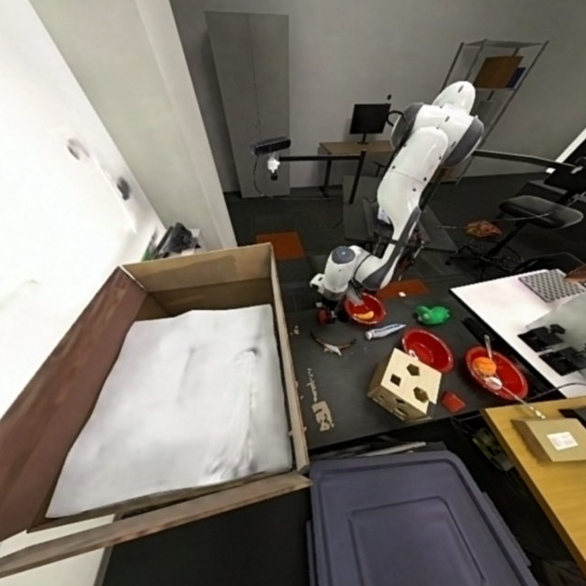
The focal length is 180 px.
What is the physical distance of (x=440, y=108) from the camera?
454 millimetres

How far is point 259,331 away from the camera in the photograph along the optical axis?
482 millimetres

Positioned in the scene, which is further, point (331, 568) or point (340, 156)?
point (340, 156)

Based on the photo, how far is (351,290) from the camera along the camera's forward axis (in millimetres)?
660

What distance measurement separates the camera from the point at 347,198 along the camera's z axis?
1196mm

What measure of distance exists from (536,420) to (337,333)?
62.3 cm

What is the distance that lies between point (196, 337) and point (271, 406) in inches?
10.87

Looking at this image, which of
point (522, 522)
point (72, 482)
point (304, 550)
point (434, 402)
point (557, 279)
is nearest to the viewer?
point (72, 482)

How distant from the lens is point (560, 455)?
0.48m

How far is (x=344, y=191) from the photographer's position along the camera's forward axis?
4.182 feet

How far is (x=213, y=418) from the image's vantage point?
14.05 inches

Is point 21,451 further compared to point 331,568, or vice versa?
point 331,568

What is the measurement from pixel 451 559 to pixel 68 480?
27.22 inches

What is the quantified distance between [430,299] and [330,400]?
0.72m

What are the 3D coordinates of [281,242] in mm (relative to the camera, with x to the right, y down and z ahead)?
(-162, -705, 2457)

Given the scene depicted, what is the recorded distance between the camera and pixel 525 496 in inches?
37.86

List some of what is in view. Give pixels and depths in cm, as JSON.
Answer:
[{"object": "wooden shape sorter cube", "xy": [414, 376], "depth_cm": 53.4}, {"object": "black clamp", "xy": [568, 364], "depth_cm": 78.5}, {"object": "chequered board", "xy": [556, 291], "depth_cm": 106.1}, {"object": "flat cardboard box", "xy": [555, 434], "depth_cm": 50.7}, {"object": "white packing sheet", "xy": [185, 426], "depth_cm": 34.4}]

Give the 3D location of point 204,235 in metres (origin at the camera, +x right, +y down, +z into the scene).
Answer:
(-0.684, -0.438, 1.351)
